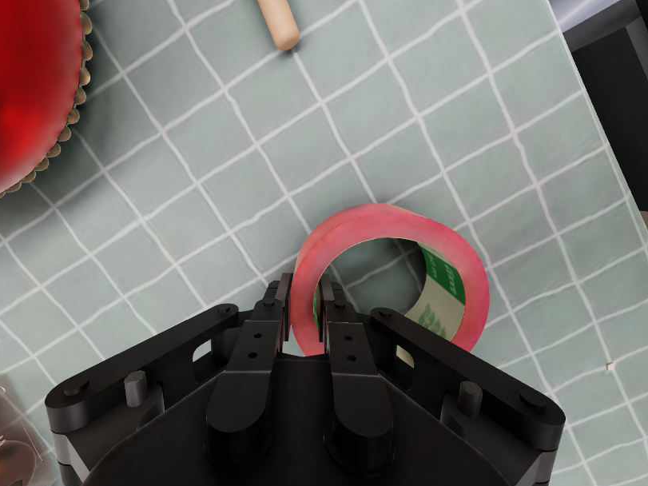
Q: Find the depth of the red tape roll seen at (454,270). (in millimetres) Number only.
A: 137
Q: whats closer to the camera the spot at pixel (321,83) or the wooden drumstick seen at (282,13)
A: wooden drumstick seen at (282,13)
Q: Say the depth of the spot at pixel (298,229). (in millimetres) Number only.
A: 175
Q: Depth of the spot at pixel (638,148) from the viewer in millimetres? Number only.
A: 198
Q: The spot at pixel (531,161) — depth in millimetres? Number only.
A: 175
Q: Tell me the distance between the camera and the spot at pixel (630,338). (in millimetres) Number only.
A: 214
Q: Depth of the spot at pixel (560,327) from the viewer in millimetres? Number only.
A: 208
Q: Could you estimate how far the spot at pixel (288,17) is from the camera in millimetres? Number only.
A: 130
